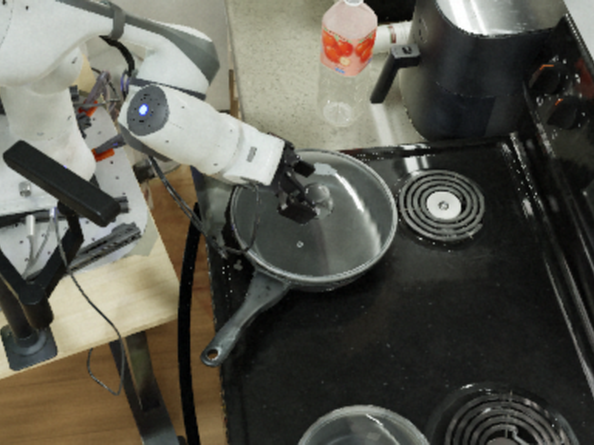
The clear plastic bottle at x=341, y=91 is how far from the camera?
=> Roughly 156 centimetres.
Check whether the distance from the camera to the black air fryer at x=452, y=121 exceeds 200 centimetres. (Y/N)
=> N.
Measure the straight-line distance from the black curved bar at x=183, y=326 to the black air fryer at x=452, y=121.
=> Roughly 60 centimetres.
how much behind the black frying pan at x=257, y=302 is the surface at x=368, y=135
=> Roughly 37 centimetres.
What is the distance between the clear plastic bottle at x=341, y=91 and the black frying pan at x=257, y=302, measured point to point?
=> Roughly 48 centimetres.
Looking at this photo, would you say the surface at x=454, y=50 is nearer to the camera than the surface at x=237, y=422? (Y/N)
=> N.
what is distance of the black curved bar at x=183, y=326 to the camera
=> Roughly 141 centimetres.
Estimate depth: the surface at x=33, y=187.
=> Roughly 153 centimetres.
